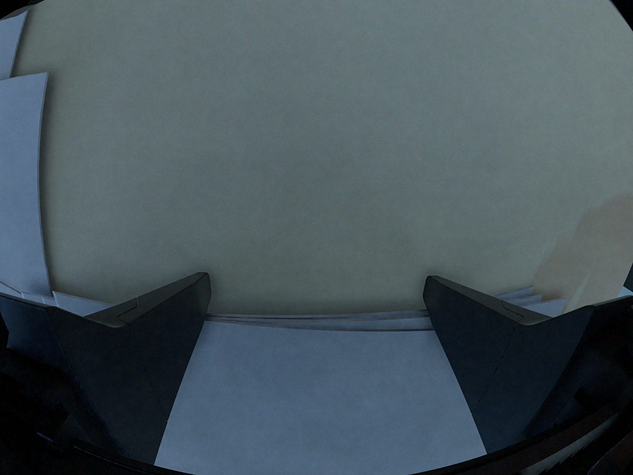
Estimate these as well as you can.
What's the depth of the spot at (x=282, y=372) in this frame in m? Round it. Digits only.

0.11

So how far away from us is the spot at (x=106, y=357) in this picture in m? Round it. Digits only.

0.05

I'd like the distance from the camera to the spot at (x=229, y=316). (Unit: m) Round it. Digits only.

0.10

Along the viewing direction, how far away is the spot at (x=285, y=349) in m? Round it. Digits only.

0.11

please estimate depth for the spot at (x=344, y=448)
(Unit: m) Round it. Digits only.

0.13

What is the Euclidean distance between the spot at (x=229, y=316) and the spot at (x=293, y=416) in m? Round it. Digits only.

0.06

